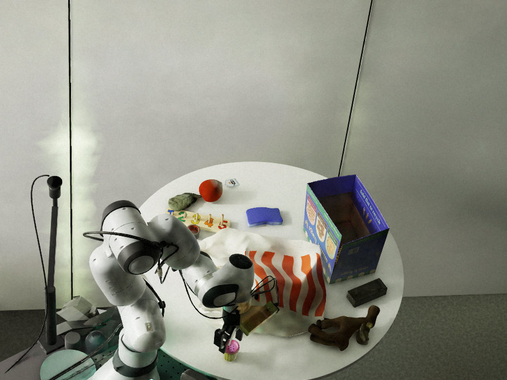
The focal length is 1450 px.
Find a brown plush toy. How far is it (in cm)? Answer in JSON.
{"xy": [361, 324], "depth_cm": 446.9}
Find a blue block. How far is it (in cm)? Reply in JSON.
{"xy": [251, 214], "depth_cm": 476.9}
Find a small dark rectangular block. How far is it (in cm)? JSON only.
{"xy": [364, 294], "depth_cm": 459.3}
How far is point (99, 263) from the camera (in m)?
3.827
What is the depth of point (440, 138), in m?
5.335
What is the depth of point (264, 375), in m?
4.373
